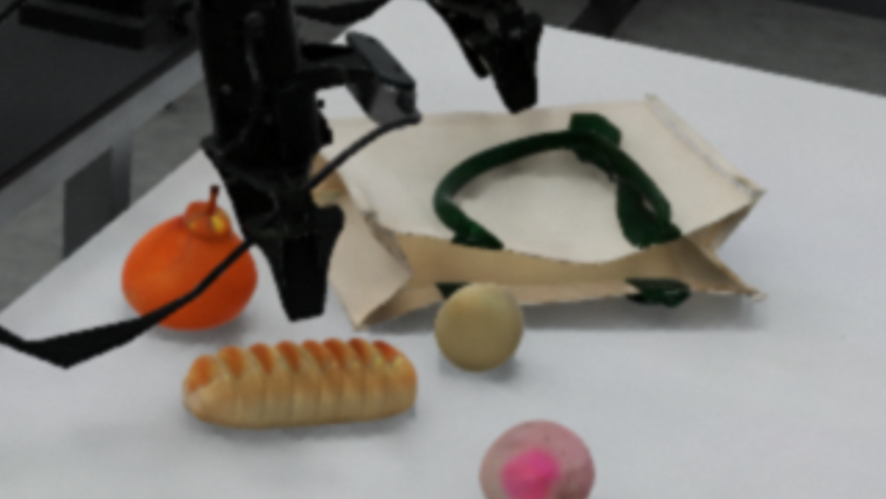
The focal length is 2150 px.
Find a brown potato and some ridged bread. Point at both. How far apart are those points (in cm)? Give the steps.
Brown potato: pixel (469, 339), depth: about 142.4 cm
Ridged bread: pixel (231, 378), depth: about 131.4 cm
Gap in the image plane: about 14.8 cm
Depth gap = 142.4 - 131.4 = 11.0 cm
Straight-line distance = sqrt(gap in the image plane^2 + depth gap^2) = sqrt(14.8^2 + 11.0^2) = 18.4 cm
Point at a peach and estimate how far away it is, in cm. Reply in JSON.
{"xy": [530, 467], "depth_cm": 123.6}
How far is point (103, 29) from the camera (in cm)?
168.4
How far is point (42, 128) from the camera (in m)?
1.521
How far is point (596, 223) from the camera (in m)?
1.561
